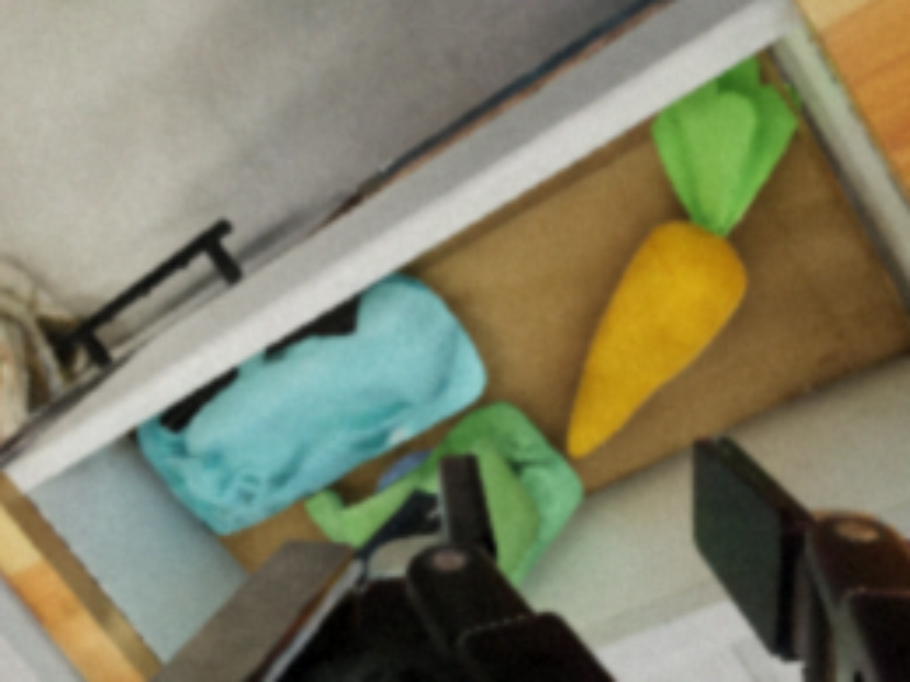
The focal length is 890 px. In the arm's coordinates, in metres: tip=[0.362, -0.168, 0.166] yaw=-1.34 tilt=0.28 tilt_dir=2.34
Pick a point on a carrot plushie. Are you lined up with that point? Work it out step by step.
Carrot plushie: pixel (645, 330)
Spot straight below the gripper: (597, 218)
Offset right in the picture ~ 0.017 m
Offset up in the picture ~ -0.035 m
Picture right, in the arm's axes = (cos(yaw), sin(yaw)) = (cos(-1.34), sin(-1.34)) = (0.229, -0.973)
Picture up, in the arm's axes = (-sin(yaw), cos(yaw)) = (0.973, 0.229)
Move = offset right * picture right + offset up * picture up = 0.017 * (0.229, -0.973) + (-0.035) * (0.973, 0.229) = (-0.030, -0.025) m
New position = tip + move = (0.362, -0.168) + (-0.030, -0.025) = (0.332, -0.193) m
Distance to move = sqrt((-0.030)**2 + (-0.025)**2) = 0.039 m
Lined up (within 0.02 m)? 0.039 >= 0.02, so no
